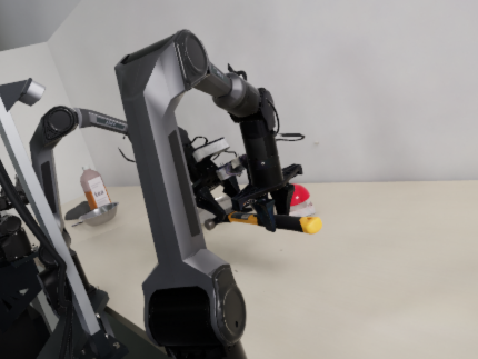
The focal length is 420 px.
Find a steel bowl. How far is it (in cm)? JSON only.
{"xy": [90, 220], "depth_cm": 168.1}
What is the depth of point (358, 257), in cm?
76.2
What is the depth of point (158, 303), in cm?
44.3
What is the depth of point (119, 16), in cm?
186.2
